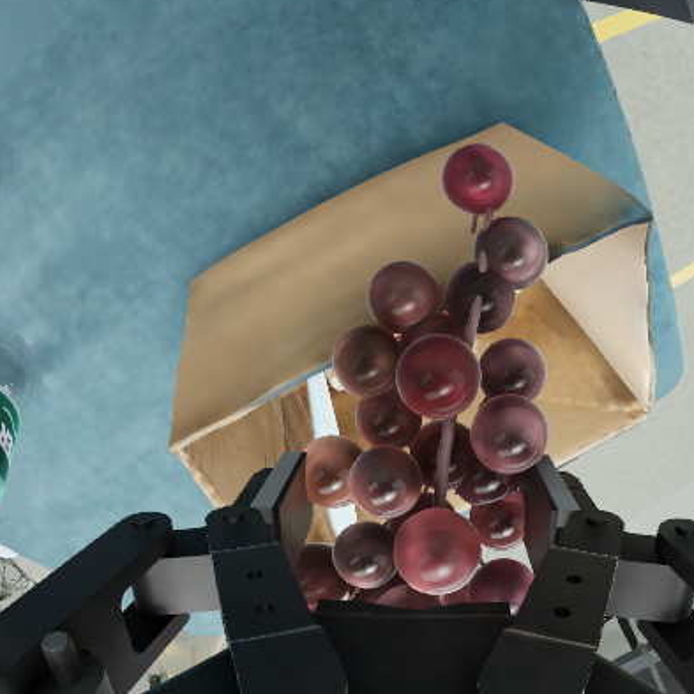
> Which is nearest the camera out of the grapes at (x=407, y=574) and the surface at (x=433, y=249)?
grapes at (x=407, y=574)
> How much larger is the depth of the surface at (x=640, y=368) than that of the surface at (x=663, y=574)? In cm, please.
19.1
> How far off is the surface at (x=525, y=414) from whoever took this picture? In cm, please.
12.5
